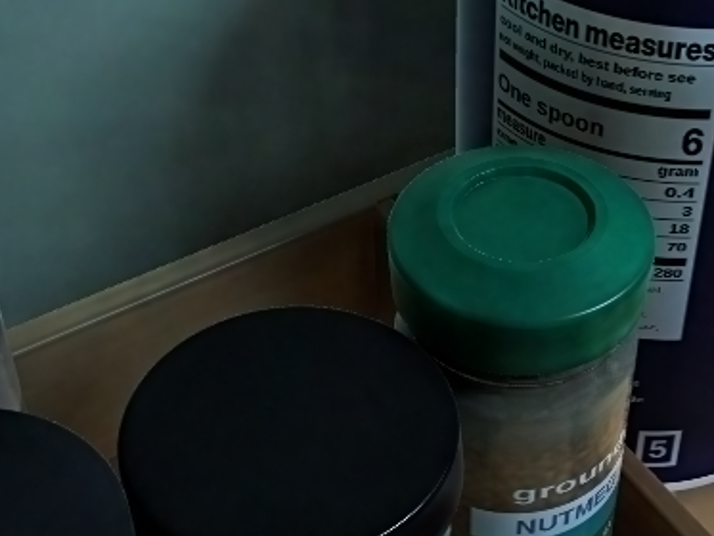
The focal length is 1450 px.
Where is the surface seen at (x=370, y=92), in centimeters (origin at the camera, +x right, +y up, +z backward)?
(0.3, 4.2, -34.7)

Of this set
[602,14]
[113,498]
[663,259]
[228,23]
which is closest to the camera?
[113,498]

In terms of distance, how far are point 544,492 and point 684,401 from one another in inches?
3.01

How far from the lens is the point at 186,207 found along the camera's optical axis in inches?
13.65

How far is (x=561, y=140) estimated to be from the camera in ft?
0.87

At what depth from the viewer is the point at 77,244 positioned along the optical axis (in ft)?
1.12

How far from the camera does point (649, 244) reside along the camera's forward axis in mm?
221

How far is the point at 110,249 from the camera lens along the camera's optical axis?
1.133ft

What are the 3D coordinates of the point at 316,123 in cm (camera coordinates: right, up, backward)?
(-0.9, 3.4, -34.7)

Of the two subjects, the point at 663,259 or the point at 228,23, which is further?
the point at 228,23

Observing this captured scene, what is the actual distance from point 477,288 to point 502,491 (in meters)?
0.04

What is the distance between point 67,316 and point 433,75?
105 millimetres

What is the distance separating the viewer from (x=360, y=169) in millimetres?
362

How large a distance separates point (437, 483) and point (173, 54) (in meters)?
0.15

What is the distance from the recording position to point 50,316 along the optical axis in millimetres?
315

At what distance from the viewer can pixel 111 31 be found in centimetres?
30.8

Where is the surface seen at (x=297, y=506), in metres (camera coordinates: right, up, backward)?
(-0.008, -0.033, -0.199)

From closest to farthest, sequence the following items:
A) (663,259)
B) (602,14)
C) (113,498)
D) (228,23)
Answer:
1. (113,498)
2. (602,14)
3. (663,259)
4. (228,23)

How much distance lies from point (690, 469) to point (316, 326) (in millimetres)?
132

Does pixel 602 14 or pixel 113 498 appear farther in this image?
pixel 602 14

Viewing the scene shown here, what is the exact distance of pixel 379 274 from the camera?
1.149 feet

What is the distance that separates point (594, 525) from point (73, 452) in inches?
3.85
